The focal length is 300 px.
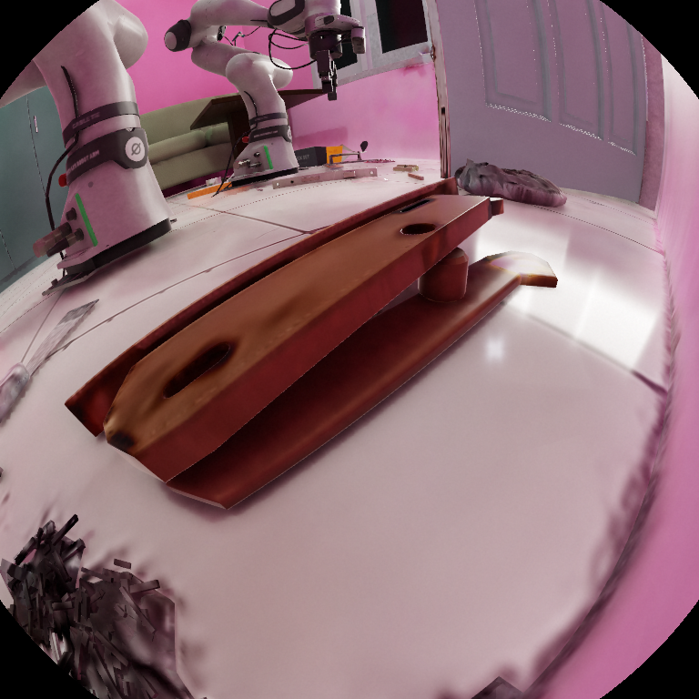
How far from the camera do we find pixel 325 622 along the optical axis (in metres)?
0.04

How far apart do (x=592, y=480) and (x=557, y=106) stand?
74.4cm

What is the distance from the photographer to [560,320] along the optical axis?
0.12 metres

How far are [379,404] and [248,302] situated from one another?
0.180ft

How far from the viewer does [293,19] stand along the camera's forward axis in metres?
0.36

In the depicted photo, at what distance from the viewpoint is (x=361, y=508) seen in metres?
0.07

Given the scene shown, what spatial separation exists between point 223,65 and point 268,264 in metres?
0.96

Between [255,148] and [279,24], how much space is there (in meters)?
0.37

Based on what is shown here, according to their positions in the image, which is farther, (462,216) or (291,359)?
(462,216)

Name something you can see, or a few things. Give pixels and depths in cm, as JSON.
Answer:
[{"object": "crumpled cloth rag", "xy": [473, 181], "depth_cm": 35.4}]

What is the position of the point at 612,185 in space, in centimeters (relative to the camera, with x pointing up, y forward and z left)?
(46.1, 50.2, -73.9)

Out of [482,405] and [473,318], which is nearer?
[482,405]

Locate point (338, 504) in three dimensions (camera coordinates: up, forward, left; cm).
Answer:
(-3.9, 6.8, 0.3)

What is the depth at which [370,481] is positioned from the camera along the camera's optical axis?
0.07 meters

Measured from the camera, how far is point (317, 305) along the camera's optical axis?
78 millimetres

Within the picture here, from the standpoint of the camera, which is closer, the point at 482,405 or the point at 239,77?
the point at 482,405

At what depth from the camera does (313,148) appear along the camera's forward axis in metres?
1.10

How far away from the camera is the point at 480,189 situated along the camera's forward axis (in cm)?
35.5
